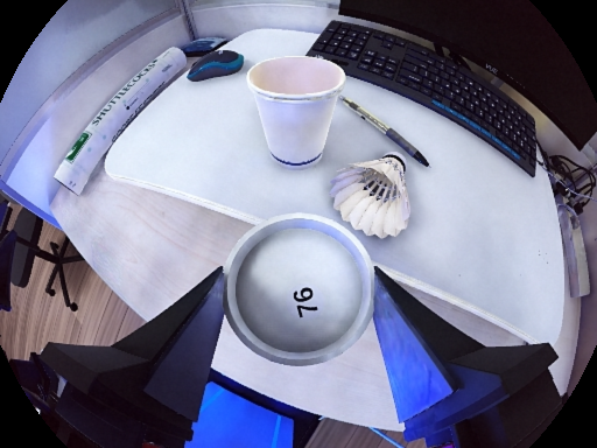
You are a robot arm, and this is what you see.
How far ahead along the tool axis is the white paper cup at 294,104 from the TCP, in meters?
0.071m

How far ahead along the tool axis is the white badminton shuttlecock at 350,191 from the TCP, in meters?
0.099m

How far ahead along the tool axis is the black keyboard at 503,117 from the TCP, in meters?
0.206m

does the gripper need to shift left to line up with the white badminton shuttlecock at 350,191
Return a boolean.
false

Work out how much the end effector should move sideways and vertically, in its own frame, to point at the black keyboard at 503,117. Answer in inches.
13.2in right; 4.3in up

